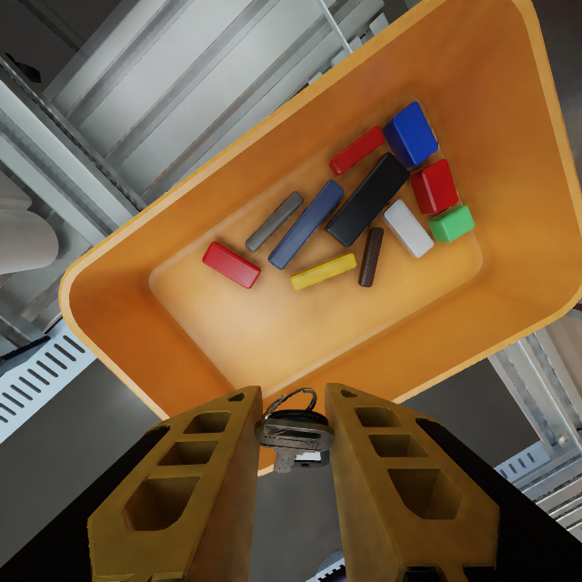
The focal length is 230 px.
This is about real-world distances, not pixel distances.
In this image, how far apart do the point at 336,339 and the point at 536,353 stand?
0.208 meters

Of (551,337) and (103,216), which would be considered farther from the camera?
(551,337)

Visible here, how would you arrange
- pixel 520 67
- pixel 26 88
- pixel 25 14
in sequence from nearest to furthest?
1. pixel 520 67
2. pixel 26 88
3. pixel 25 14

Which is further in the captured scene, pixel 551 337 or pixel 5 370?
pixel 551 337

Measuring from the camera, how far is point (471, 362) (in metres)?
0.133

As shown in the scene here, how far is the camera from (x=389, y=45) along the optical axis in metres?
0.093

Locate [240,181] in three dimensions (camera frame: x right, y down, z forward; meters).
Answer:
(-0.028, -0.061, 0.125)

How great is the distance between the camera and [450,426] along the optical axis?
224 mm

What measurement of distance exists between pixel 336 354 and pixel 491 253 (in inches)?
5.45

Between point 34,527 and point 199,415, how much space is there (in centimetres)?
34.8

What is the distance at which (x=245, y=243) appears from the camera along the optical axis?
15.8 centimetres

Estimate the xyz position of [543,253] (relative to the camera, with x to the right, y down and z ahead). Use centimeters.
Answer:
(15.2, -2.3, 13.6)

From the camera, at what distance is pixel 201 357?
7.13 inches

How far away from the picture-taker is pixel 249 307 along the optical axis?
0.177 m

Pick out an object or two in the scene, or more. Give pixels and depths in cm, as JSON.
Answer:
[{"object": "black key tag", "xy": [297, 442], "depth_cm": 7.6}]

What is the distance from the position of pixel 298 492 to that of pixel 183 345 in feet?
0.662

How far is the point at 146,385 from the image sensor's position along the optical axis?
5.28 inches

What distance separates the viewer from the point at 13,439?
20.1 cm
